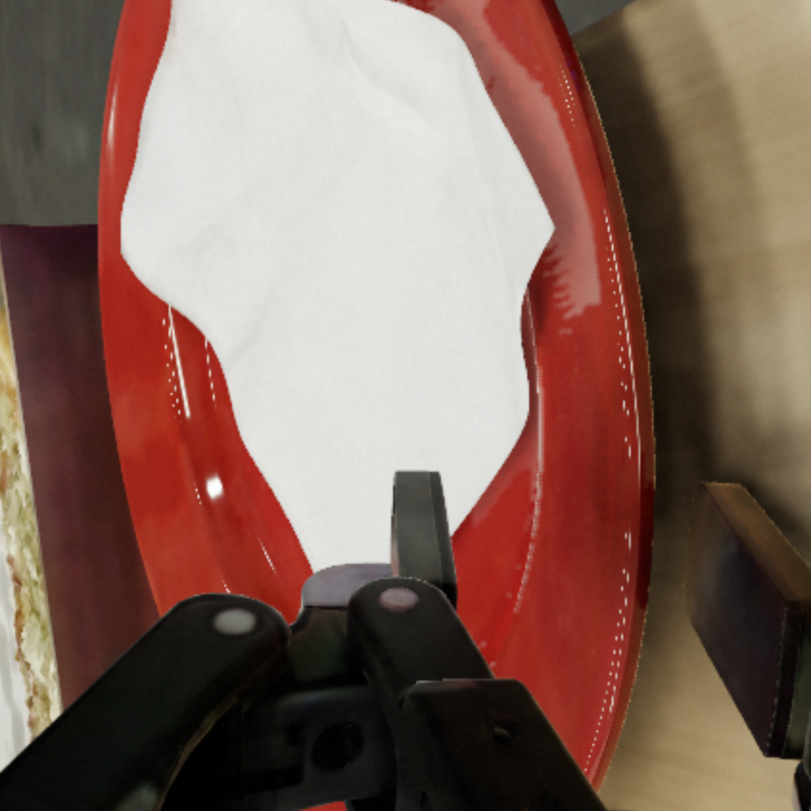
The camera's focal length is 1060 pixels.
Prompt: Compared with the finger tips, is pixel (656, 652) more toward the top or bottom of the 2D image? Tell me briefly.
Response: Pixel (656, 652) is nearer the bottom of the 2D image than the finger tips.

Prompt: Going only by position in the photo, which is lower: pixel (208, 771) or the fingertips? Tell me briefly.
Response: In the photo, pixel (208, 771) appears lower than the fingertips.

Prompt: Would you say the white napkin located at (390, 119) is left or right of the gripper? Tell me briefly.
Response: Measured against the claw, the white napkin lies left.

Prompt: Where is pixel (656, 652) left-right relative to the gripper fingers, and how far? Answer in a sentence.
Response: The off-center distance of pixel (656, 652) from the gripper centerline is 0.9 inches to the right.

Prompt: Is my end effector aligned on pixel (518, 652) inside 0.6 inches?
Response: no

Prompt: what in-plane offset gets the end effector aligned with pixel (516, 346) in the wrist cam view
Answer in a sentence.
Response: For a straight-on approach to pixel (516, 346), shift the end effector 0.1 inches to the left and 0.7 inches up.

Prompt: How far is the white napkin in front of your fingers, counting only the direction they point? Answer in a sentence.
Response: Along where the gripper points, the separation between its tips and the white napkin is 3.1 inches.

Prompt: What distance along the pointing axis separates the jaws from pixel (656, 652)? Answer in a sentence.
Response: Moving straight along its axis, the tool tip reaches the level of pixel (656, 652) after 0.6 inches.

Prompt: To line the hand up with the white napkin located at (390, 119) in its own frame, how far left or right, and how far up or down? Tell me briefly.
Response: Move 1.0 inches to the left and 2.2 inches up.

